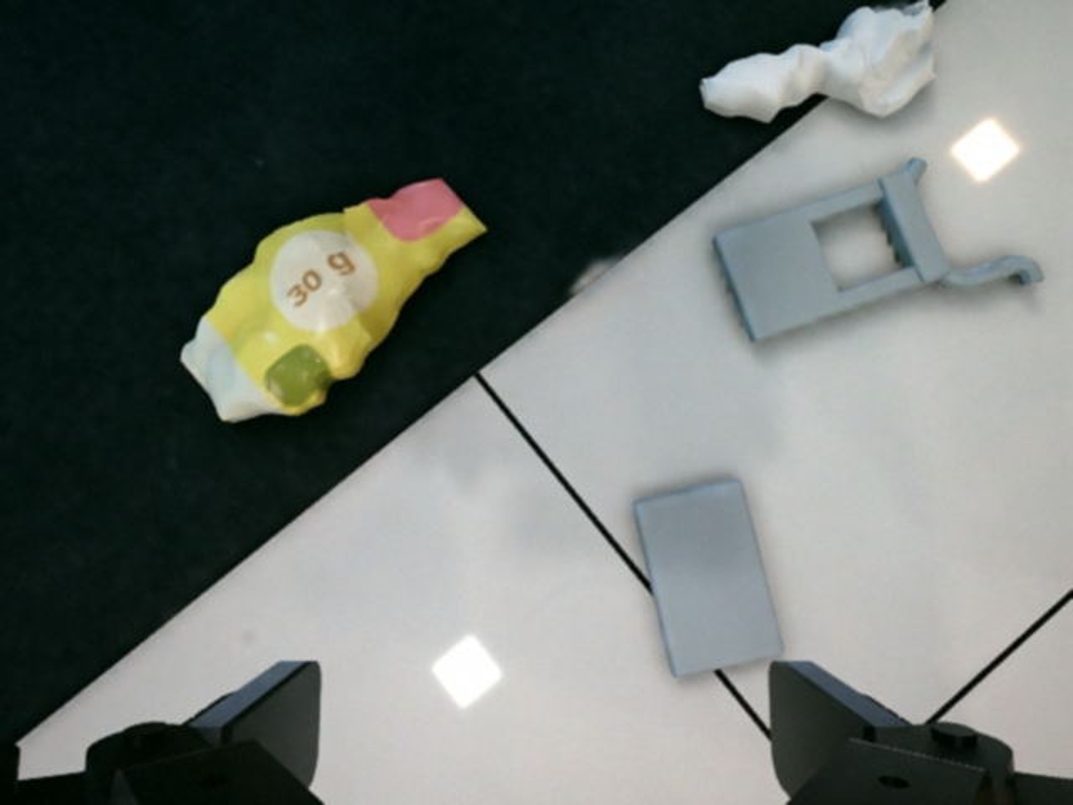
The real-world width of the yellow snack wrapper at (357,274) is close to 6.3 centimeters.
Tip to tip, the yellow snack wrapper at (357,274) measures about 13.0 centimeters.
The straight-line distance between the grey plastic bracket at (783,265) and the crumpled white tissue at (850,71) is 8.9 centimeters.
